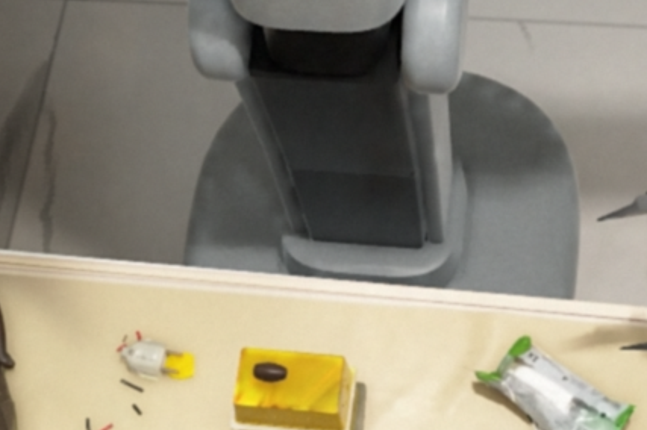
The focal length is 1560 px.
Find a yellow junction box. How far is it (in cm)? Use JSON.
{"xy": [276, 389], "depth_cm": 137.6}
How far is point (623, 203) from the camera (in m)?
2.461
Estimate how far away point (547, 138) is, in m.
2.234
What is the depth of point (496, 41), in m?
2.615
